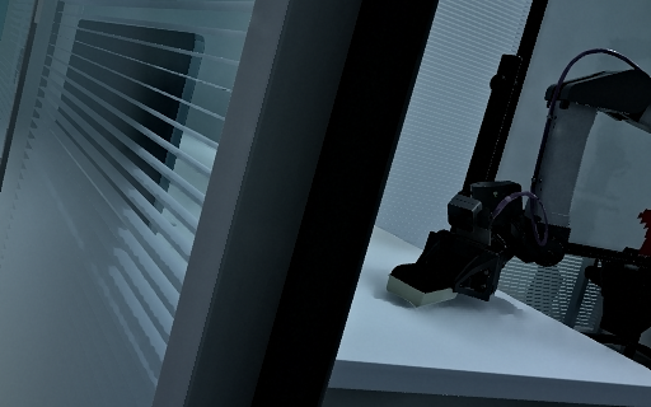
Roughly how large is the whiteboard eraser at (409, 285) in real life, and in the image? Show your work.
Physical size ≈ 8.8 cm
Opposite edges: (386, 287), (451, 282)
Apparent size = √((451 - 386)² + (287 - 282)²) = 65 px
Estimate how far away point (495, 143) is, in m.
1.325
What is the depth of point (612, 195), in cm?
155.8
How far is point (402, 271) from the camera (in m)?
0.907
